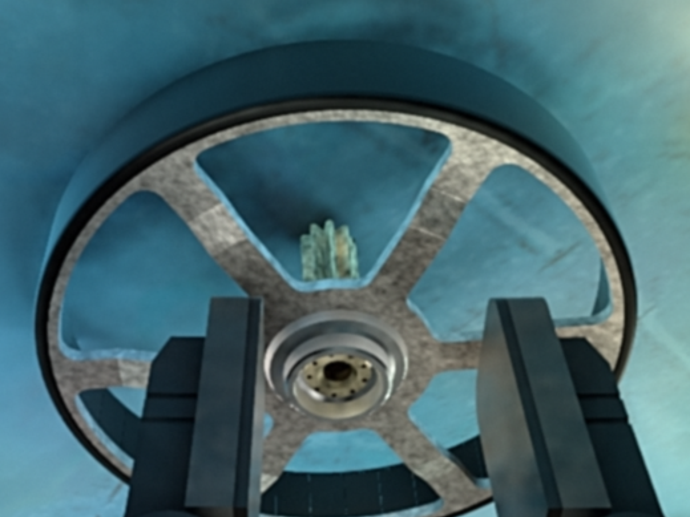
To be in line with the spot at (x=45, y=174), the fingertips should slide 46 millimeters left.
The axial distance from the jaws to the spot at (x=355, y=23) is 32 millimeters.
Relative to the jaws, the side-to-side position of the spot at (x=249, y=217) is 18 millimeters left.
